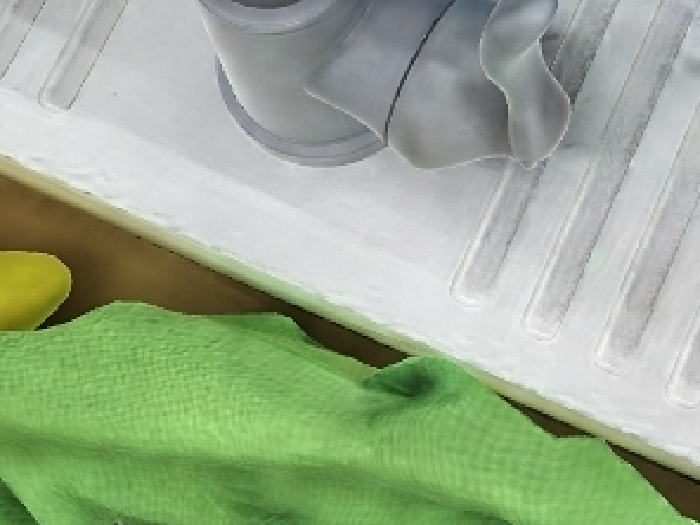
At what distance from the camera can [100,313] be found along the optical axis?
14.30 inches

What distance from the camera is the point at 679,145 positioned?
30.4 centimetres

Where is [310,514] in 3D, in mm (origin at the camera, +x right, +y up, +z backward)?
(-10, -69, -369)

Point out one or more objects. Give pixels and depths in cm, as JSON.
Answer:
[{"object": "grey tap", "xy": [452, 88], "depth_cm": 24.9}]

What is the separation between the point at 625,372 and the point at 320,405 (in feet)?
0.273

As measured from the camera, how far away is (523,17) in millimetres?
201

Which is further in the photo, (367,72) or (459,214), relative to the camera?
(459,214)

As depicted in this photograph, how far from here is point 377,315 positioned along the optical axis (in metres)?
0.305

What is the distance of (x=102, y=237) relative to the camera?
422 millimetres

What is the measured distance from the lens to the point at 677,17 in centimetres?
31.1

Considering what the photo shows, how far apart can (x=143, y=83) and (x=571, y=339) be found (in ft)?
0.392

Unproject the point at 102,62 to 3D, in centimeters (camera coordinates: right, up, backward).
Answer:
(-5.9, 4.8, -32.4)

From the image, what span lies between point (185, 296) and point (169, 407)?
0.236ft

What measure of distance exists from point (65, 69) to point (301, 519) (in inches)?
5.38

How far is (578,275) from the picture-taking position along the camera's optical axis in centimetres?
30.2

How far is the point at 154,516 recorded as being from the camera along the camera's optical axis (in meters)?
0.368
